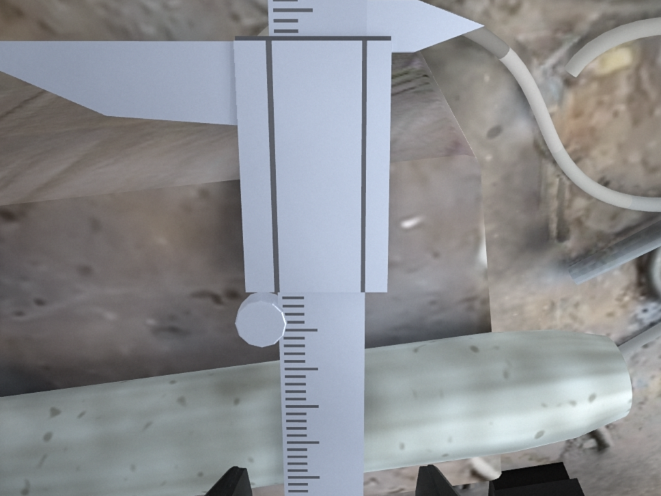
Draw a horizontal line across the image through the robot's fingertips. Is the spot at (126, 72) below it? No
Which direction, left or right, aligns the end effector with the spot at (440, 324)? Right
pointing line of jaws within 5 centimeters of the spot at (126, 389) No
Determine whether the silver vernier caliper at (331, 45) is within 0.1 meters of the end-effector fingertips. Yes
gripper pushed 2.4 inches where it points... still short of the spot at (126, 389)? No
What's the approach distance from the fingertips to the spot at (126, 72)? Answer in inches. 2.1 inches
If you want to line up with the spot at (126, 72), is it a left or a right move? Left
